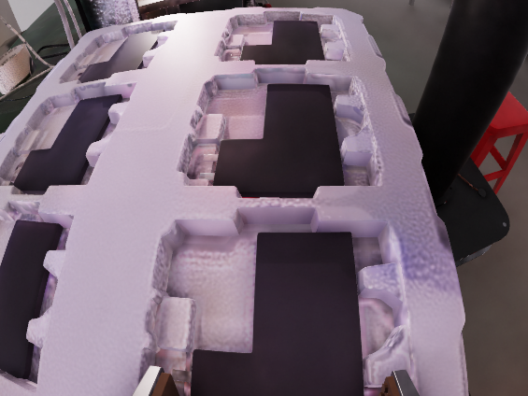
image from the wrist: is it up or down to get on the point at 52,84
up

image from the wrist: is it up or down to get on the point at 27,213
up

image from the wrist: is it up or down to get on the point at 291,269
up

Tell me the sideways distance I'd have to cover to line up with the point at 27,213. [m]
left by 0.144

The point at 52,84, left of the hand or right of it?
left

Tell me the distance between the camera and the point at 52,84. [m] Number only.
0.179

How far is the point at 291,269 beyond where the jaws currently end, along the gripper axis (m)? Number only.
0.034

